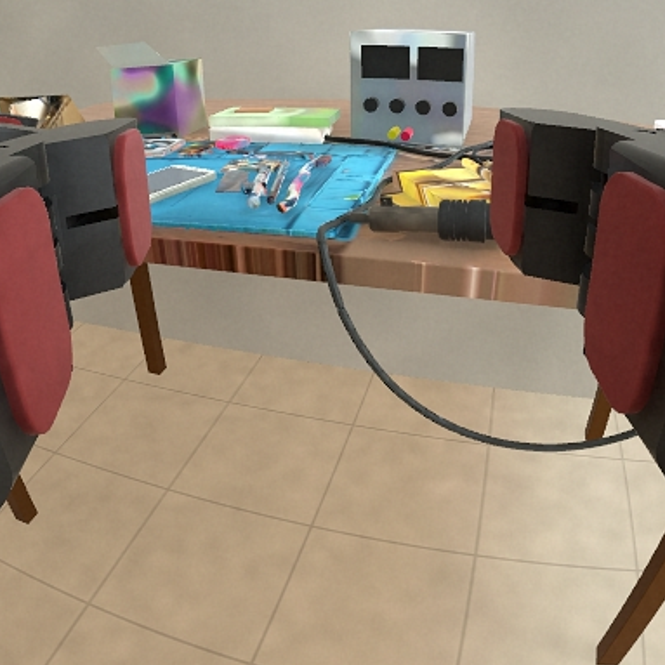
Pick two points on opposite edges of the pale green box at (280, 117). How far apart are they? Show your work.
Actual size ≈ 18.1 cm
Edge pixels: (210, 116), (338, 118)
Size in pixels = √((338 - 210)² + (118 - 116)²) = 128 px
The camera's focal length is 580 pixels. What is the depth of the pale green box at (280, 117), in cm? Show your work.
Distance from the camera = focal length · actual size / size in pixels = 580 · 18.1 / 128 = 82.0 cm
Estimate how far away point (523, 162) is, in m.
0.130
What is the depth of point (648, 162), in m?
0.075
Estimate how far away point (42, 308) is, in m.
0.080
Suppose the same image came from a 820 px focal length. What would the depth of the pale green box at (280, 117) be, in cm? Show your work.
Distance from the camera = focal length · actual size / size in pixels = 820 · 18.1 / 128 = 116.0 cm
